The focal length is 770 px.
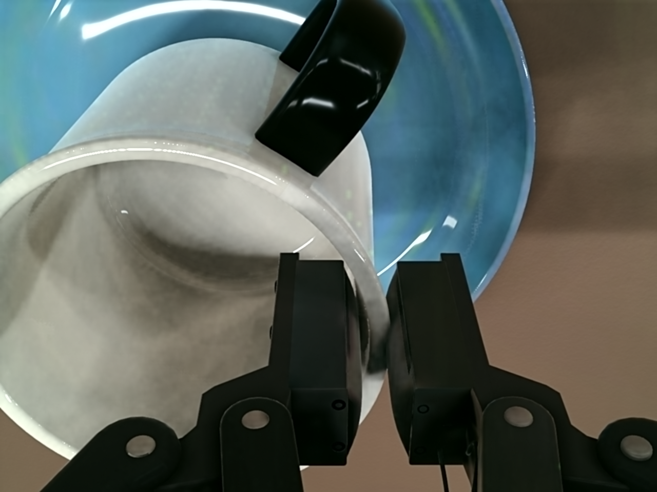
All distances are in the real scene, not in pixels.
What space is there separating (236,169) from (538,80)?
15.1 centimetres

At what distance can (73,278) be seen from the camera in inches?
8.28

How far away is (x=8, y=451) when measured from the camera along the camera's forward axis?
360 mm

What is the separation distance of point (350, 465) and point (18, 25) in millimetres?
234

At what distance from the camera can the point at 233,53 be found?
0.200 metres

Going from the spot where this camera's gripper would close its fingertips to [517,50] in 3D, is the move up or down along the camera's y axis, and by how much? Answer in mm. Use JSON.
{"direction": "up", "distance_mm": 66}

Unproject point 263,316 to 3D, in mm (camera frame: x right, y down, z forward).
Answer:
(-20, 22, 238)

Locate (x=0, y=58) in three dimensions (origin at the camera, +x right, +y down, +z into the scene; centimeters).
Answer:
(-10.5, -6.0, 24.7)

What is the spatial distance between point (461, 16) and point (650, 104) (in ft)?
0.270

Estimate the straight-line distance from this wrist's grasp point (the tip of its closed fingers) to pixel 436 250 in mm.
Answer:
95

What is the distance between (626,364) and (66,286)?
0.230 metres

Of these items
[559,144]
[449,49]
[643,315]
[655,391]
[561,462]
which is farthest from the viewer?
[655,391]

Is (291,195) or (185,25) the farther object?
(185,25)

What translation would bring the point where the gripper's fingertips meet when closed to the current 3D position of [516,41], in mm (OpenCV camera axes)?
(42, -68, 30)

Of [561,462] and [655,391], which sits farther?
[655,391]

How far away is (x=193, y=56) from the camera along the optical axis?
0.645ft

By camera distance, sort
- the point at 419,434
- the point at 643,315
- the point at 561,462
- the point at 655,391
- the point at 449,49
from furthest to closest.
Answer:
the point at 655,391
the point at 643,315
the point at 449,49
the point at 419,434
the point at 561,462

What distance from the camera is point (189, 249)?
249 millimetres

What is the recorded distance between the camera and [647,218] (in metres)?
0.285

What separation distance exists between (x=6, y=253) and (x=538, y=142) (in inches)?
7.13

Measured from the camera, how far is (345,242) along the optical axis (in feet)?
0.495

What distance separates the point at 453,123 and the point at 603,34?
0.187 feet

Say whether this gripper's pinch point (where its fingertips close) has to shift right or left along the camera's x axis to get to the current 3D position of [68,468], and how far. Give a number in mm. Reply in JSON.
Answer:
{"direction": "left", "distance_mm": 50}

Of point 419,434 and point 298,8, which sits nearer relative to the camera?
point 419,434

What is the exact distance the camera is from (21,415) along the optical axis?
0.588 feet

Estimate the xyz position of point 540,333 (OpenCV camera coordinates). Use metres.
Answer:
(0.087, 0.036, 0.314)

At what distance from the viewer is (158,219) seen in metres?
0.244
